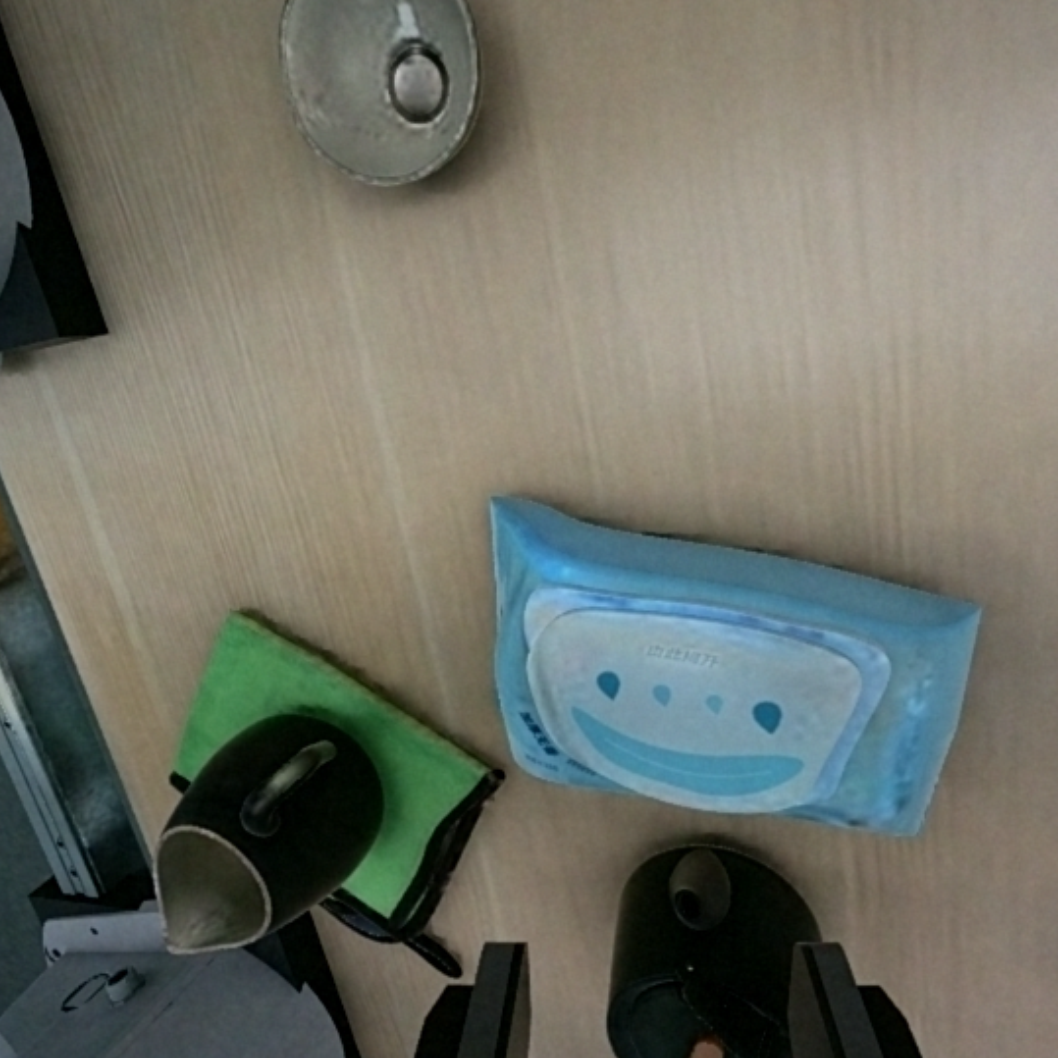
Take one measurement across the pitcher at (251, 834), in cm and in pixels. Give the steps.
Actual size ≈ 7.9 cm
Edge pixels: (194, 777), (319, 902)
Size in the image = √((319 − 194)² + (902 − 777)²) = 177 px
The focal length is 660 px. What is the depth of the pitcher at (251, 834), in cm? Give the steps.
Distance from the camera = focal length × actual size ÷ size in the image = 660 × 7.9 ÷ 177 = 29.5 cm
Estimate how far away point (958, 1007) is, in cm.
29.6
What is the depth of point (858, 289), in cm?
22.6
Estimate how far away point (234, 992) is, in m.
0.367
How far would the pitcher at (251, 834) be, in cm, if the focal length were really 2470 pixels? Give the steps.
Distance from the camera = focal length × actual size ÷ size in the image = 2470 × 7.9 ÷ 177 = 110.2 cm
